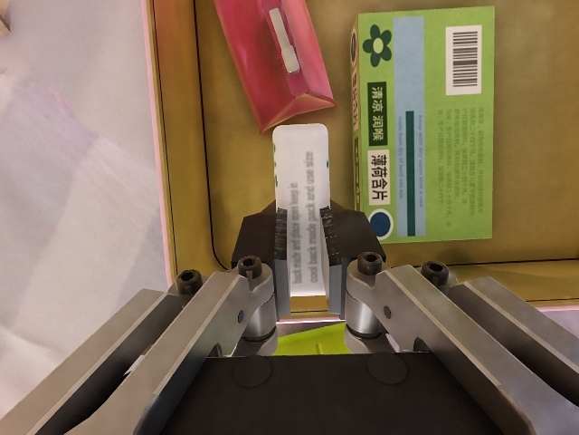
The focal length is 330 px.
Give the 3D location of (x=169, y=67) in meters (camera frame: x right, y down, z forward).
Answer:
(-0.053, -0.067, 0.145)

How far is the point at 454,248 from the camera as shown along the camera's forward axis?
20.1 centimetres

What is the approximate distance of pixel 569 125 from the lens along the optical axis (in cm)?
19.3

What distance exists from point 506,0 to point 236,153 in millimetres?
178

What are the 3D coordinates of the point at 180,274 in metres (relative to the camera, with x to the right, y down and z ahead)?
(-0.023, 0.012, 0.069)

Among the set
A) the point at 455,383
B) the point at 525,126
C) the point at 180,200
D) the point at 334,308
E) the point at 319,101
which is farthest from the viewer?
the point at 525,126

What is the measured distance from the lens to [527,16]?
187mm

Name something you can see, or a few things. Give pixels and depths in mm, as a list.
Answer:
- flat green medicine box (405,68): 167 mm
- pink pouch (290,53): 130 mm

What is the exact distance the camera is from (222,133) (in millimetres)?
195

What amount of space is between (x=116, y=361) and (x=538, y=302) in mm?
158

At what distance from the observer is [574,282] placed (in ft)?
0.531

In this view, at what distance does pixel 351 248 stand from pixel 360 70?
120 millimetres

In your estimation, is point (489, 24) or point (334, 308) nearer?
point (334, 308)

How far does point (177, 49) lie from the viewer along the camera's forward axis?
0.157 meters

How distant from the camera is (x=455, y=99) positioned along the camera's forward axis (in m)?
0.169

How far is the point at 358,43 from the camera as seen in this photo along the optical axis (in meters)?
0.166

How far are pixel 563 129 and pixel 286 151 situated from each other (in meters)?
0.189

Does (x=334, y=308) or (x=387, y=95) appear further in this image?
(x=387, y=95)
